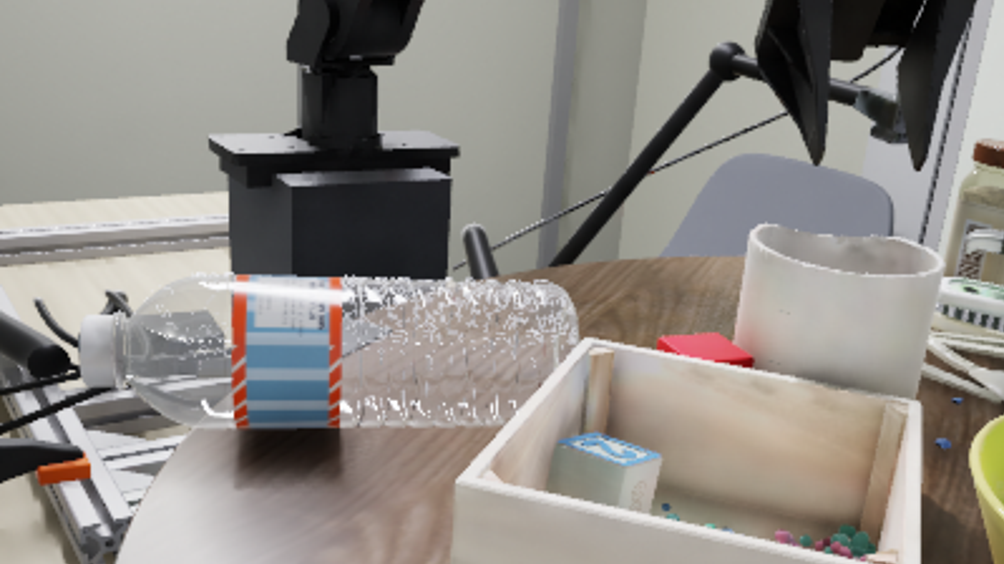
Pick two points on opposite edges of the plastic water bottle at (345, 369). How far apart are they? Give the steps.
Physical size ≈ 6.4 cm
Edges: (345, 274), (345, 428)
Size in the image = 428 - 274 = 154 px
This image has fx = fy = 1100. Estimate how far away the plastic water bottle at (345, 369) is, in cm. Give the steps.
Depth = focal length * physical size / size in the image = 1100 * 6.4 / 154 = 45.7 cm
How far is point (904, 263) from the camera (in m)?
0.468
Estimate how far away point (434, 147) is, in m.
0.948
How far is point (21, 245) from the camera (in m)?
1.320
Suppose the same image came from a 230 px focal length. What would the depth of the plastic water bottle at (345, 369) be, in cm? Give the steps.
Depth = focal length * physical size / size in the image = 230 * 6.4 / 154 = 9.6 cm
